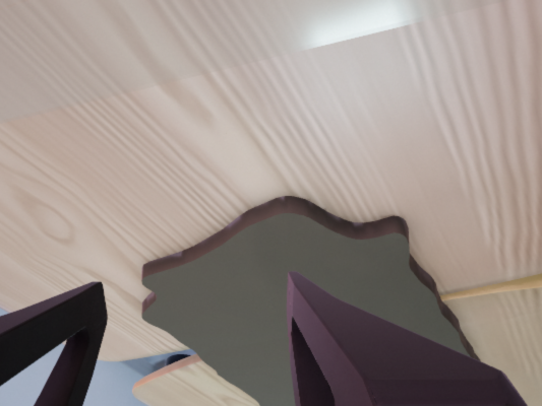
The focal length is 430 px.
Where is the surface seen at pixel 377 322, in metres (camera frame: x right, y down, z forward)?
(0.019, 0.021, 0.076)

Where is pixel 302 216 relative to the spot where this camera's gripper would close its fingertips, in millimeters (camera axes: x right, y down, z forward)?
(42, -20, 134)

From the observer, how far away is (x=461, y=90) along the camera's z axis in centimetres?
20.8

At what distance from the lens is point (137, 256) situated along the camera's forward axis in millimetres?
327

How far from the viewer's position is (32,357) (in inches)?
3.41

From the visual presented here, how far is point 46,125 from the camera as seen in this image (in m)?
0.244

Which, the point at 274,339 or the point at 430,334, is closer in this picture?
the point at 430,334

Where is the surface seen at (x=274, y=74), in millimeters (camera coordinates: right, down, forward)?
(1, -63, 209)

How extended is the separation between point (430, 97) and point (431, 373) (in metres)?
0.182

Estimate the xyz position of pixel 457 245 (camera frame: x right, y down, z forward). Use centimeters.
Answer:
(12.2, 2.8, 28.6)

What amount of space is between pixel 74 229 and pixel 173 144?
0.404 ft

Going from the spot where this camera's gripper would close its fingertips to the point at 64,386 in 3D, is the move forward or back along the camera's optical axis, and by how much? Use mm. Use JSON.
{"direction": "back", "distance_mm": 23}

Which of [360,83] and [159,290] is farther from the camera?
[159,290]

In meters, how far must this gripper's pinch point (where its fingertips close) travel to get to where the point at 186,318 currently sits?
0.254

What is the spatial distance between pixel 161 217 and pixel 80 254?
0.090 metres

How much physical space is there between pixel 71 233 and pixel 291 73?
0.691ft

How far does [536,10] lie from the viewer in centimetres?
18.0

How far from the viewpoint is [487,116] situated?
21.6 centimetres

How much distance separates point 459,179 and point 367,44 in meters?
0.099

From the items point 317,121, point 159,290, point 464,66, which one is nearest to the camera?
point 464,66

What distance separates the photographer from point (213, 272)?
31.3cm

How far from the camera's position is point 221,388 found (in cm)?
49.3

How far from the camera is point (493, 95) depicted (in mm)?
208

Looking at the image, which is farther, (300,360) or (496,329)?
(496,329)

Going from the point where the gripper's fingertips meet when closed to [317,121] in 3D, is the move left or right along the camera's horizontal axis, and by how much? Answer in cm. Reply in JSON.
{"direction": "right", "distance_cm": 4.7}

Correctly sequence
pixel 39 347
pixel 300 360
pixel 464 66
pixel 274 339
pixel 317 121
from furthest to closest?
pixel 274 339
pixel 317 121
pixel 464 66
pixel 300 360
pixel 39 347

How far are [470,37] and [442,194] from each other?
0.312 feet
